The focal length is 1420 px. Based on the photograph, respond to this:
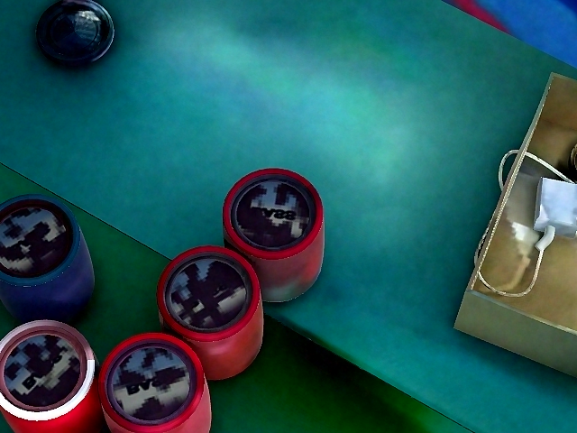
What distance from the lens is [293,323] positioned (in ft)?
3.616

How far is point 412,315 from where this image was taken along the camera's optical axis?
110.4cm

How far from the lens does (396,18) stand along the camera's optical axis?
123.0 centimetres

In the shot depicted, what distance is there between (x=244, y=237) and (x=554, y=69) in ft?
1.102

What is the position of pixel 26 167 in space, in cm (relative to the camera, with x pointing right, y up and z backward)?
(-21.5, 4.0, -116.8)

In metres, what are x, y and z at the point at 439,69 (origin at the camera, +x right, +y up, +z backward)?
(0.128, 0.124, -1.206)

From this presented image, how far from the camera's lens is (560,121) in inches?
46.12

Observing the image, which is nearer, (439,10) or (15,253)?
(15,253)

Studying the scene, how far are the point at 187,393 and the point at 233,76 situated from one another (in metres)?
0.325

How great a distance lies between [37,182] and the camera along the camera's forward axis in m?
1.161

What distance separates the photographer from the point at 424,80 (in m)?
1.201

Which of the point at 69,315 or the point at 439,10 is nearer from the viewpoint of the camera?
the point at 69,315

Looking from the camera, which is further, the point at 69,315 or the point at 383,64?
the point at 383,64

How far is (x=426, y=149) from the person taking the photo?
1.171 m

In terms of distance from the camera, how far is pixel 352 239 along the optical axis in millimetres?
1134

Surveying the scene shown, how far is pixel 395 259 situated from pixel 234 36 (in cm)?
25.0

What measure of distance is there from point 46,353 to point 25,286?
5.5cm

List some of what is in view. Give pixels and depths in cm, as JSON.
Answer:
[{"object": "red speaker", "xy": [198, 294], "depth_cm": 102.4}, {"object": "white charger", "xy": [562, 213], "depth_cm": 111.3}, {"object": "dark round cover", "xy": [66, 44], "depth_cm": 121.8}]
